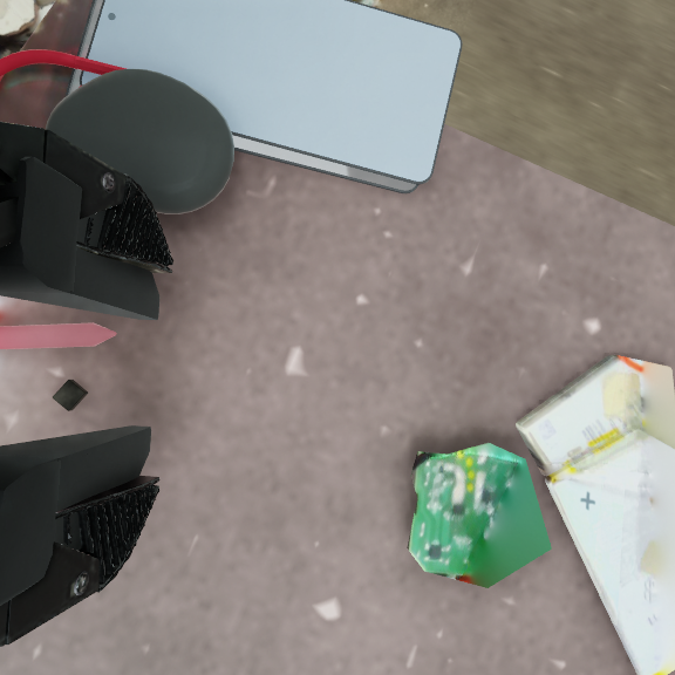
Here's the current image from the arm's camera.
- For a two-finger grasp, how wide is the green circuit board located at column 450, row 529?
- 5 centimetres
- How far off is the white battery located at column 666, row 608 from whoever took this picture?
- 22 centimetres
